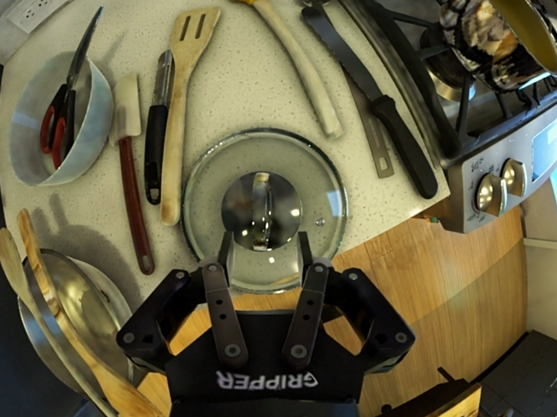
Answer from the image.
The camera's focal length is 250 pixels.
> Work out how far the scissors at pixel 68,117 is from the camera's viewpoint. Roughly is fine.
about 20 cm
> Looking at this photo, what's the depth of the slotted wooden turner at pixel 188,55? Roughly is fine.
about 24 cm
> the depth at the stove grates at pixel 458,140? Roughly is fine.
about 22 cm
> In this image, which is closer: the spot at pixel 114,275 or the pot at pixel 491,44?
the pot at pixel 491,44
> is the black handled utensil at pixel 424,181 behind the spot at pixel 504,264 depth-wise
no
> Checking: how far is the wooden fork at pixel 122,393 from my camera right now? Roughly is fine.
about 17 cm
